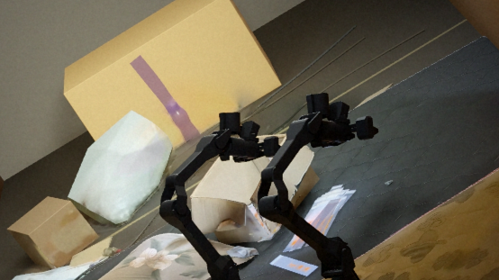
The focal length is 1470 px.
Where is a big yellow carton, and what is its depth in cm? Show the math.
Location: (213, 49)
Opposite edges: (87, 129), (250, 29)
Apparent span = √((250 − 87)² + (129 − 29)²) = 191 px
Real span ≈ 80.2 cm
Depth = focal length × real span ÷ apparent span = 1470 × 80.2 ÷ 191 = 617.2 cm
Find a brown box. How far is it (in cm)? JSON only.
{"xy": [56, 238], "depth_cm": 576.9}
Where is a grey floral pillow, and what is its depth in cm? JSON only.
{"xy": [145, 279], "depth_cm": 464.7}
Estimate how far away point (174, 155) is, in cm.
620.1
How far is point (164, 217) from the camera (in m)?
4.295
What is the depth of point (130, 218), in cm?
583.3
